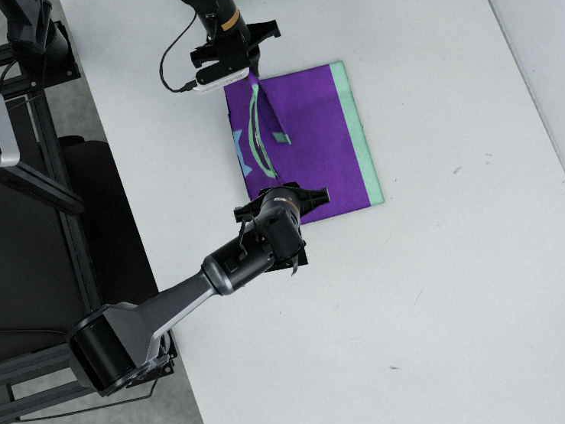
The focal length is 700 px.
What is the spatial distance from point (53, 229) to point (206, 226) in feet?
0.992

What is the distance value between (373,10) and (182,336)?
0.733 m

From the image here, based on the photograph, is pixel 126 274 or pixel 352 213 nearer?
pixel 352 213

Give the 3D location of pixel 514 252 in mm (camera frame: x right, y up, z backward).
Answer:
(435, -75, -1331)

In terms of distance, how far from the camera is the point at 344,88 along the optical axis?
135.7 centimetres

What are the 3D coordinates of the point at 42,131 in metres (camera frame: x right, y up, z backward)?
(-0.480, 0.161, -1.376)

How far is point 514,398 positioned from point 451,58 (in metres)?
0.649

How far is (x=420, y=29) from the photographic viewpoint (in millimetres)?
1383

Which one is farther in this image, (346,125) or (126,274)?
(126,274)

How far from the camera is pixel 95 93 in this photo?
4.410 ft

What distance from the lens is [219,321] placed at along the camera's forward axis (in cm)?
129.6

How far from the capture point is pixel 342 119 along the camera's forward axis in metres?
1.348

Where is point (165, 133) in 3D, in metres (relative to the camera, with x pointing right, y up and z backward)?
(-0.226, 0.151, -1.339)

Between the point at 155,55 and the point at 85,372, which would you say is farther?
the point at 155,55

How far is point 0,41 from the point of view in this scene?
2.122 metres

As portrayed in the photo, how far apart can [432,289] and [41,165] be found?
2.591 ft

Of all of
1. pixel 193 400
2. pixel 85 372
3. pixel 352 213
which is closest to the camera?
pixel 85 372

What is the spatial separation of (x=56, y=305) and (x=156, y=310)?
0.553 m

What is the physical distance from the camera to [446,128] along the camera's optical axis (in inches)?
53.46

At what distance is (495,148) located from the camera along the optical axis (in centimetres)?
135.6

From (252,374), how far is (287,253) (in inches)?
18.41

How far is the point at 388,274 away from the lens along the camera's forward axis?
131.8cm

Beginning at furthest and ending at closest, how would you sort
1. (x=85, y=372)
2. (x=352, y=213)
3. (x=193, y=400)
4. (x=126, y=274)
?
(x=193, y=400) > (x=126, y=274) > (x=352, y=213) > (x=85, y=372)
